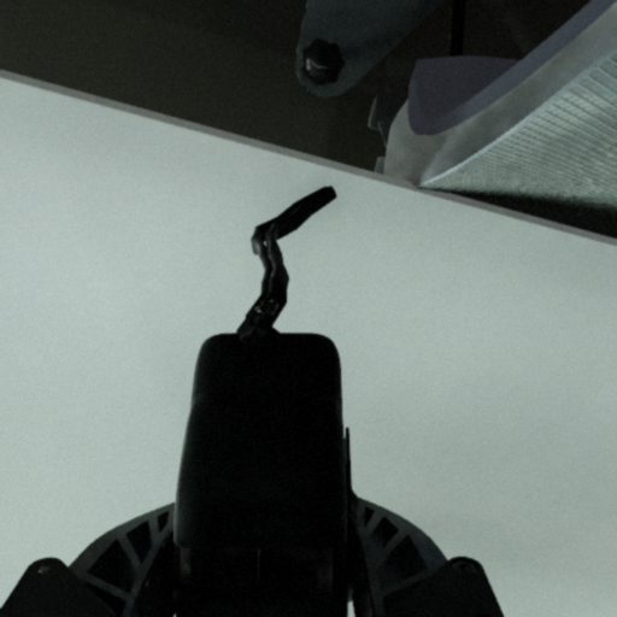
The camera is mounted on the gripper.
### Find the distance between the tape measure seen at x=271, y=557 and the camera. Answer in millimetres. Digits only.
152

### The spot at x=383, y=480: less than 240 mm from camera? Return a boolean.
False

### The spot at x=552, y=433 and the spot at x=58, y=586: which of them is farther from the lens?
spot at x=552, y=433

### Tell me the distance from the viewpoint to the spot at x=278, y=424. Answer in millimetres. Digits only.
165

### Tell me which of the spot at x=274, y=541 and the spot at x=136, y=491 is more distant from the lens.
spot at x=136, y=491

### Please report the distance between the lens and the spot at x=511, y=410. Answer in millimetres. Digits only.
424

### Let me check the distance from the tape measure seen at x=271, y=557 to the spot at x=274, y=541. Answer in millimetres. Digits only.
4

